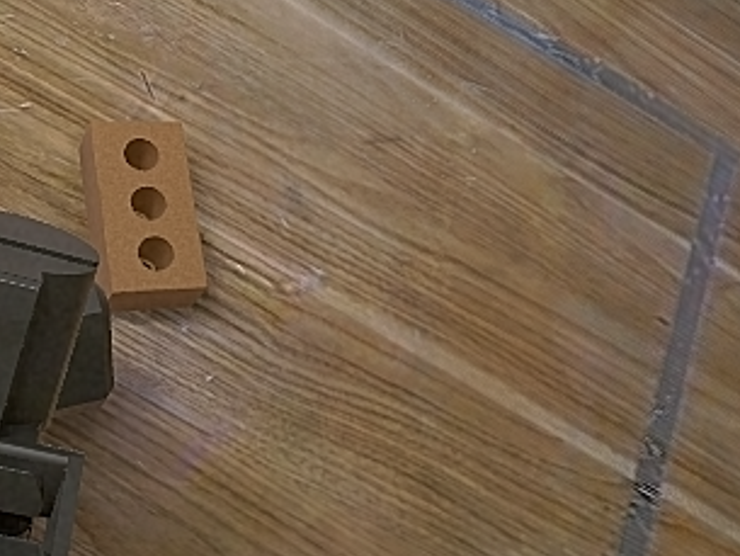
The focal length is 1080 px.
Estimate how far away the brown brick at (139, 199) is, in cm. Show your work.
Real size ≈ 10.3 cm
Edges: (129, 121), (155, 308)
Size in the image = √((155 - 129)² + (308 - 121)²) = 189 px
Depth = focal length · real size / size in the image = 1080 · 10.3 / 189 = 58.9 cm
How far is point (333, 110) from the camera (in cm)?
68.0
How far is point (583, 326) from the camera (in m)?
0.682
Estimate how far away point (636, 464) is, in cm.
65.8
